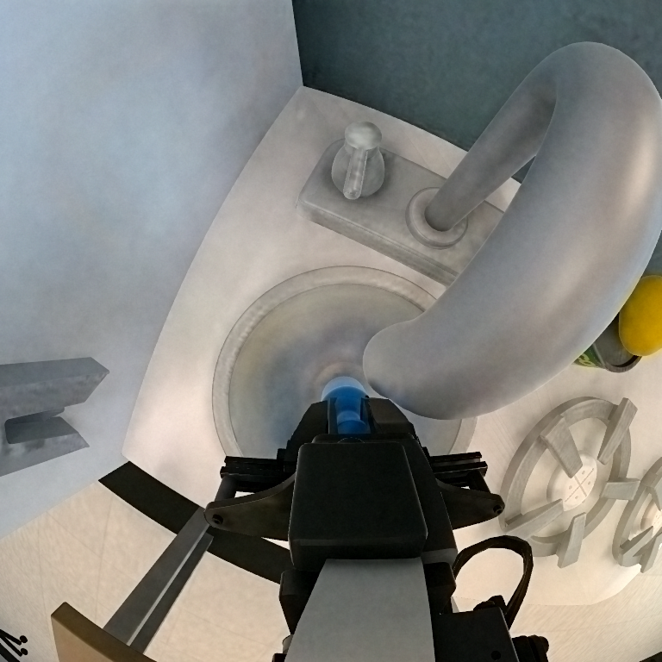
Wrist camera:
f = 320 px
### How far are you from the tap handle @ column 355, row 164? Measure from the fingertips. Measure in cm. Reply in plain English.
Distance from the fingertips to the tap handle @ column 355, row 164: 11.4 cm.

